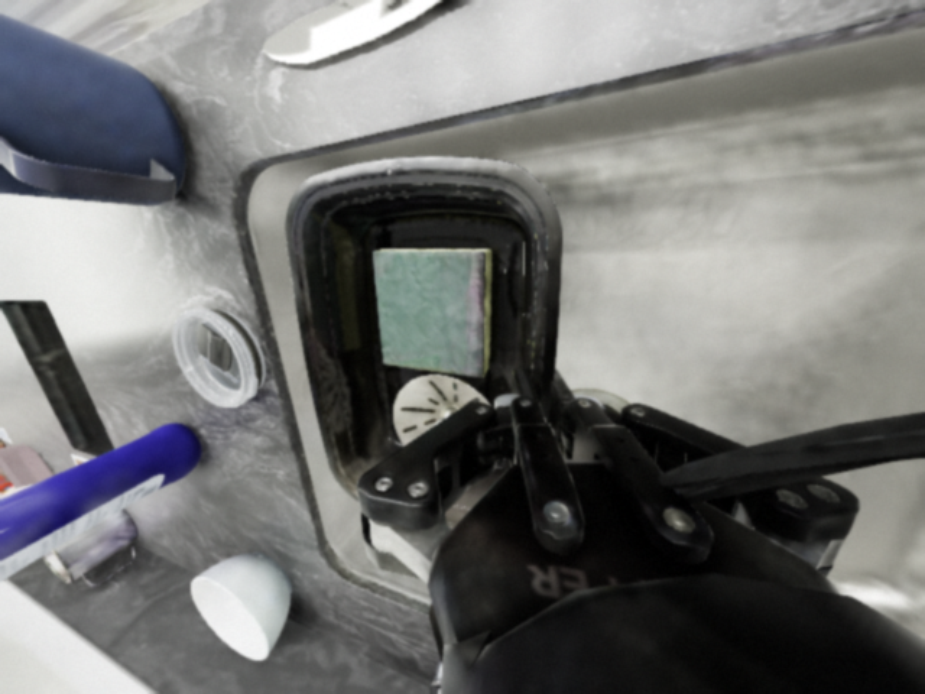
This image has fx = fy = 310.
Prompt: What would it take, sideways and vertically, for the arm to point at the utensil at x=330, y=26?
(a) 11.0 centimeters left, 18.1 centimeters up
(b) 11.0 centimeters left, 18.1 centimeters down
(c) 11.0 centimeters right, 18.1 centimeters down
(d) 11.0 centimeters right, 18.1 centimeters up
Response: a

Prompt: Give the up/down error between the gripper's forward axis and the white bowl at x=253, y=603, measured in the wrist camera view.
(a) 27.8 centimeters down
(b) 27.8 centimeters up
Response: a

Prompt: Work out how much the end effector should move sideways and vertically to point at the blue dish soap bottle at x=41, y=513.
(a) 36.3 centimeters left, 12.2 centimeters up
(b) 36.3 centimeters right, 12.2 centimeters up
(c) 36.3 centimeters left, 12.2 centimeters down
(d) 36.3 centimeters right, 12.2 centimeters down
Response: c

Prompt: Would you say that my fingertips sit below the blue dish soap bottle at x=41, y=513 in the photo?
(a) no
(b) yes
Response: a

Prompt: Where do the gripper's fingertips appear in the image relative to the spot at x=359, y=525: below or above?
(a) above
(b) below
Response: a

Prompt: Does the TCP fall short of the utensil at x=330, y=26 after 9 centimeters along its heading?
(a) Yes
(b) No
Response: b

